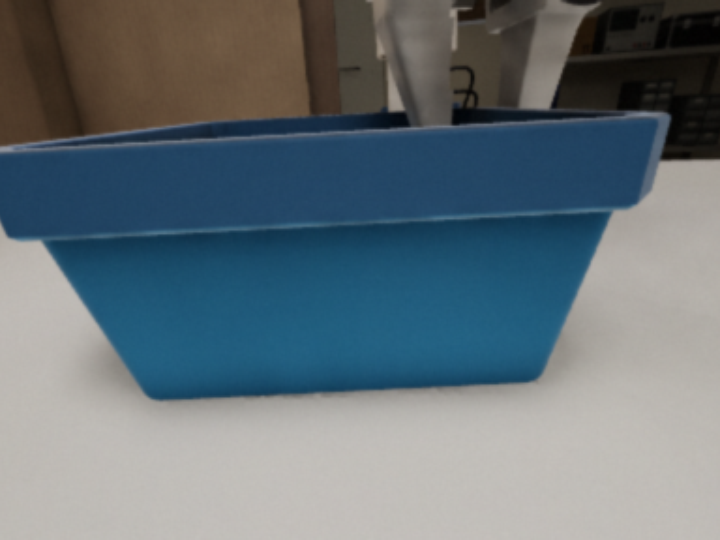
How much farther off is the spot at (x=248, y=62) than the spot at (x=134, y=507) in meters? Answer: 0.328
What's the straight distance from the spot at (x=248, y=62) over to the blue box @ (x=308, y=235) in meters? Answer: 0.404
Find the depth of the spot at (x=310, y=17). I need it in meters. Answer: 0.363
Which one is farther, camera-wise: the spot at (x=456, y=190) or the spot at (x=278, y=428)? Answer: spot at (x=278, y=428)
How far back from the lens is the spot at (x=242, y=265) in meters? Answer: 0.066
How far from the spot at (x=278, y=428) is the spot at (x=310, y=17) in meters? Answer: 0.402
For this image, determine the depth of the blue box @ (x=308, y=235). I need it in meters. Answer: 0.063
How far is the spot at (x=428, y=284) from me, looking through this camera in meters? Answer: 0.068
